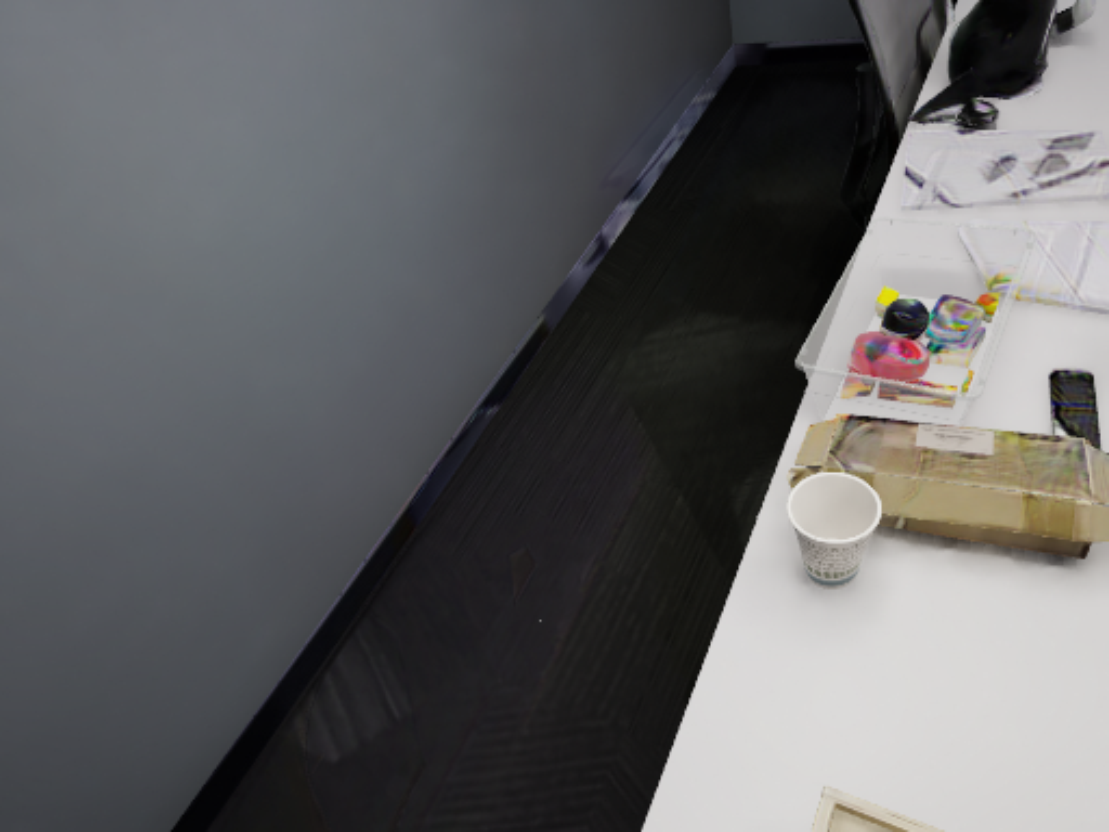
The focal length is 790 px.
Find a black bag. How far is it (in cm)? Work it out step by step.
Location: (1001, 63)
Endpoints: (953, 26), (1041, 87)
Apparent size = √((1041 − 953)² + (87 − 26)²) = 107 px
Actual size ≈ 20.2 cm
Distance from the camera = focal length × actual size ÷ apparent size = 790 × 20.2 ÷ 107 = 149.1 cm
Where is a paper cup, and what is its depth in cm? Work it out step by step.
Location: (817, 503)
Endpoints: (823, 472), (855, 576)
Apparent size = √((855 − 823)² + (576 − 472)²) = 109 px
Actual size ≈ 11.8 cm
Distance from the camera = focal length × actual size ÷ apparent size = 790 × 11.8 ÷ 109 = 85.5 cm
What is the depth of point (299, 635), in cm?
177.9
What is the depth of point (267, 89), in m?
1.48
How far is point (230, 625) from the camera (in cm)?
160.3
